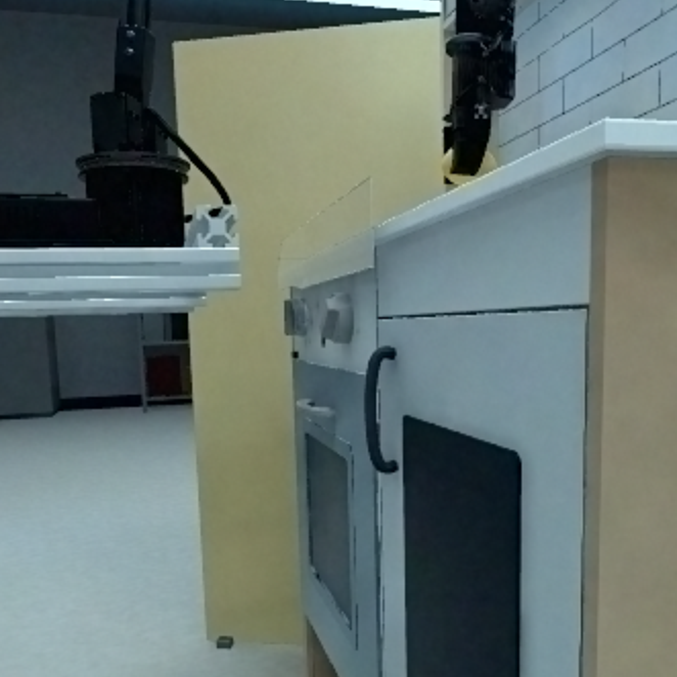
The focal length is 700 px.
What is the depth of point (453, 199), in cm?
36.3
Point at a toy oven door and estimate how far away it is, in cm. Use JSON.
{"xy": [350, 624], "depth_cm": 66.0}
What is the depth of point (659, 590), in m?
0.281
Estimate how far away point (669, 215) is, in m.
0.262
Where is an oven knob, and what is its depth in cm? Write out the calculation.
Pixel: (336, 313)
Opposite edges: (336, 292), (336, 343)
Apparent size = 343 - 292 = 51 px
True size ≈ 4.3 cm
Distance = focal length × true size / apparent size = 700 × 4.3 / 51 = 59.0 cm
